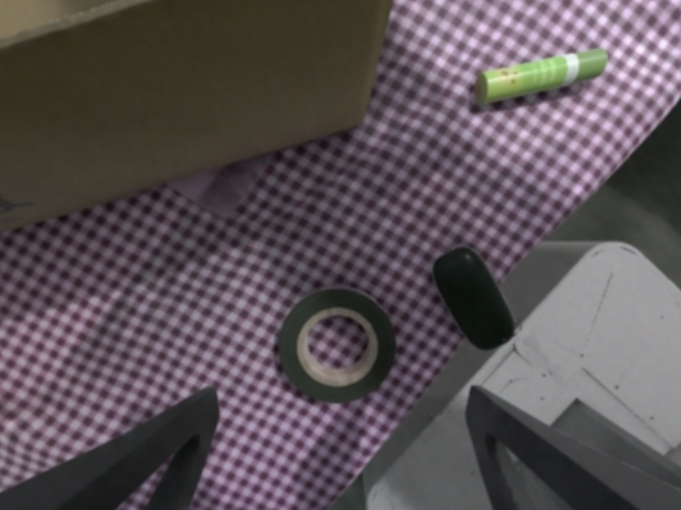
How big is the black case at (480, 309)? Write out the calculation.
True span: about 6.1 cm
Opposite edges: (447, 251), (501, 346)
Span in the image = sqrt((501 - 447)^2 + (346 - 251)^2) = 109 px
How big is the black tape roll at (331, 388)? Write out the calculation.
True span: about 6.3 cm
Opposite edges: (278, 344), (396, 344)
Span in the image = 396 - 278 = 118 px
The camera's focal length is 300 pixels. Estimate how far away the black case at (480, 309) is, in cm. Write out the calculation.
Depth = focal length * true span / span in the image = 300 * 6.1 / 109 = 16.8 cm
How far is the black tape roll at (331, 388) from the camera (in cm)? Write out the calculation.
Depth = focal length * true span / span in the image = 300 * 6.3 / 118 = 16.0 cm
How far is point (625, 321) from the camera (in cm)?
38.7
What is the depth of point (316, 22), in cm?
7.9
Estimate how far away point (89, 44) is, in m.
0.063
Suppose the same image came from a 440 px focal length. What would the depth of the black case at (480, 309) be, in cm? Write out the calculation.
Depth = focal length * true span / span in the image = 440 * 6.1 / 109 = 24.6 cm
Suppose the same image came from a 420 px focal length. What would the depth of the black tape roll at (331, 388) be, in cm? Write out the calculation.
Depth = focal length * true span / span in the image = 420 * 6.3 / 118 = 22.4 cm
